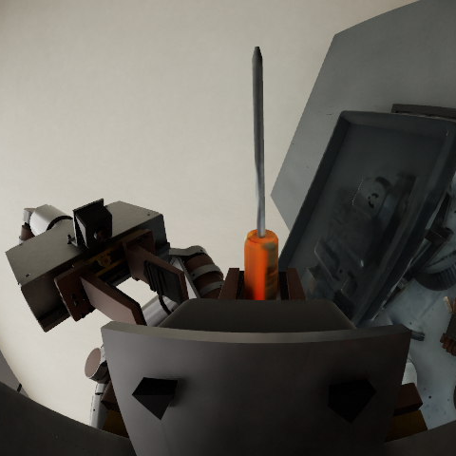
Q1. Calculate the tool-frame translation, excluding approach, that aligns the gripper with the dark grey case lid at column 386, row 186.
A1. right: 18.8 cm, down: 2.2 cm

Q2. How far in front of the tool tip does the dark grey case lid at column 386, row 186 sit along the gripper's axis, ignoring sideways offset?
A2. ~27.2 cm

